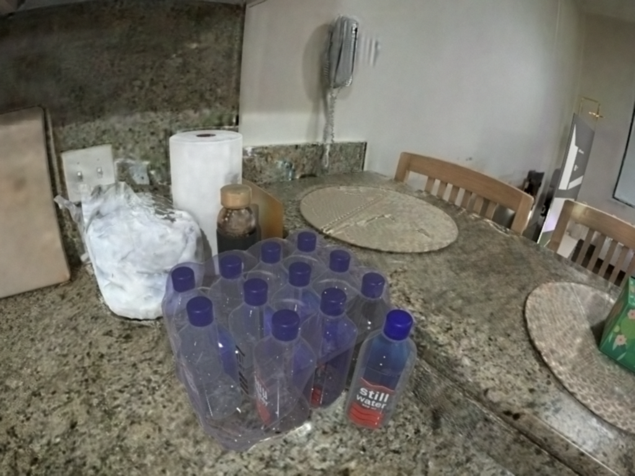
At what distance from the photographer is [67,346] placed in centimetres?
41.6

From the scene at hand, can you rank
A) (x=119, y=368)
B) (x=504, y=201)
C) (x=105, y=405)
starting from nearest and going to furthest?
1. (x=105, y=405)
2. (x=119, y=368)
3. (x=504, y=201)

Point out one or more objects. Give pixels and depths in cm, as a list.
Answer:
- wooden chair (609,227): 71.3 cm
- white plastic bag (140,252): 44.2 cm
- woven placemat (583,372): 30.5 cm

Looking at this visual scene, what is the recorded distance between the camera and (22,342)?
0.389 meters

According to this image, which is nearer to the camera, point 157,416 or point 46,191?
point 157,416

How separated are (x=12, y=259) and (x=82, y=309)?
0.690 feet

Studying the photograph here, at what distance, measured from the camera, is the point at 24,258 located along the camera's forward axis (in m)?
0.482

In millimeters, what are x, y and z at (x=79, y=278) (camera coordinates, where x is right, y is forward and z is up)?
(-530, 581, -90)

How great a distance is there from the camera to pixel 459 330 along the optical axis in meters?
0.398

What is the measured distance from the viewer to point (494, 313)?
1.421ft

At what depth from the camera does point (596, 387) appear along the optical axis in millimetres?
278

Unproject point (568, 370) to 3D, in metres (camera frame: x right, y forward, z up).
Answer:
(0.332, 0.311, -0.176)

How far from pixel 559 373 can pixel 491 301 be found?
0.560 feet

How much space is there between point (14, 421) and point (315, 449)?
17.26 inches

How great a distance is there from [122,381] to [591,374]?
66.8cm

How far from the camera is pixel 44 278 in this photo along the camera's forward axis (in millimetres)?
521

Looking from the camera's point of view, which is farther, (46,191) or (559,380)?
(46,191)

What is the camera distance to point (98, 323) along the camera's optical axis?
0.481 meters
